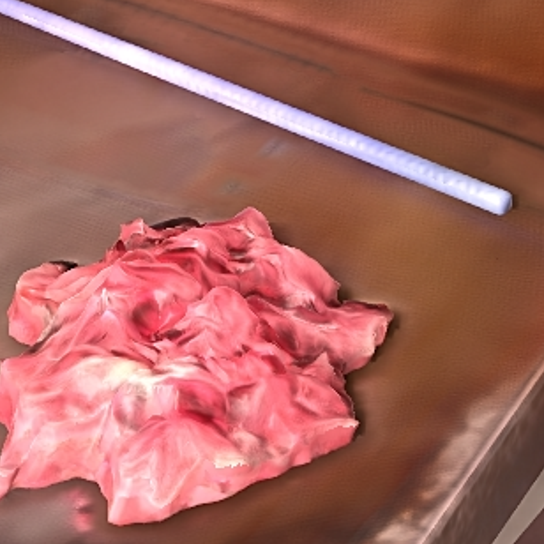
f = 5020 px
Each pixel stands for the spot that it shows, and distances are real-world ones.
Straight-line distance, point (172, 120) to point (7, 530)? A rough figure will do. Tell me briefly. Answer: Close to 0.2 meters.
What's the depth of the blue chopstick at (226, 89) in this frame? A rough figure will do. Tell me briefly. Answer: Roughly 1.5 meters.
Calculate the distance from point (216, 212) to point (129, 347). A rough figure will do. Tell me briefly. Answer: Roughly 0.1 meters.
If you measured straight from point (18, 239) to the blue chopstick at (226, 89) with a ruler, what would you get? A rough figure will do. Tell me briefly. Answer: Somewhere around 0.1 meters.
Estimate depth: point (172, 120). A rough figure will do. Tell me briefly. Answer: About 1.5 meters.
